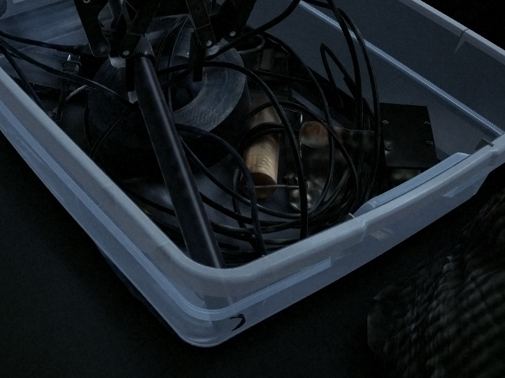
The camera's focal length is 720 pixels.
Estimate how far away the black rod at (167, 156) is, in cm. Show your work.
Physical size ≈ 2.4 cm
Edges: (157, 160), (183, 151)
Size in pixels = sqrt((183 - 157)^2 + (160 - 151)^2) = 28 px
Distance = focal length * physical size / size in pixels = 720 * 2.4 / 28 = 61.7 cm
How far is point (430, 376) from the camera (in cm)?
47.6
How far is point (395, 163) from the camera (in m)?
0.63
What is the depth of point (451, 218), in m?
0.69
